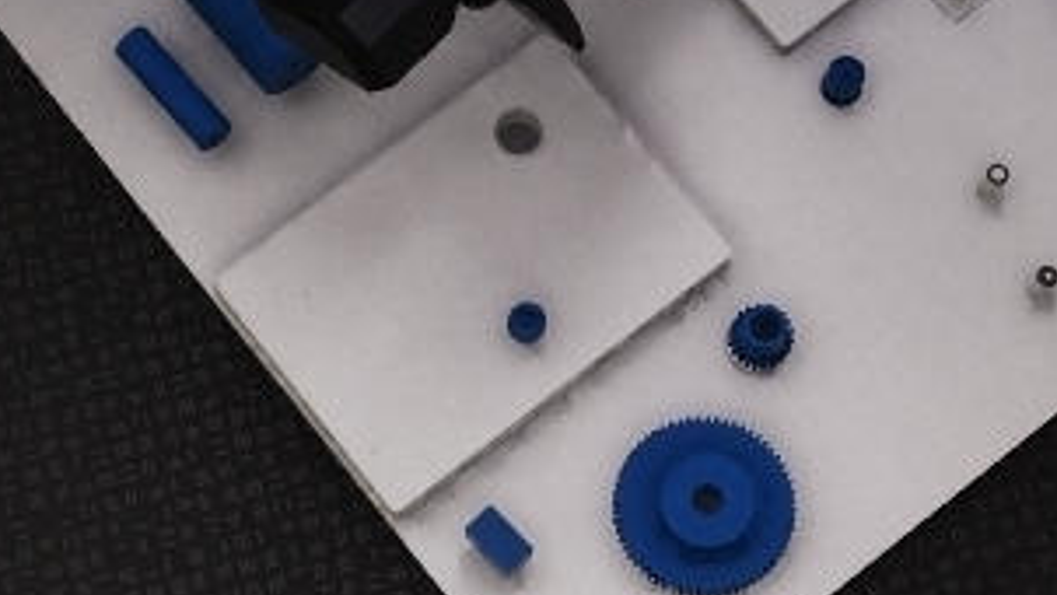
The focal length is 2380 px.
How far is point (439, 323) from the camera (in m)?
0.83
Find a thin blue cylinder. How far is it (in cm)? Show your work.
Location: (148, 57)
Edges: (125, 35), (220, 141)
Span in pixels = √((220 − 125)² + (141 − 35)²) = 142 px
Physical span ≈ 5.2 cm
Depth = focal length × physical span ÷ span in pixels = 2380 × 5.2 ÷ 142 = 87.2 cm
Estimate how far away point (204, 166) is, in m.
0.86
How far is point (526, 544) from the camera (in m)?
0.79
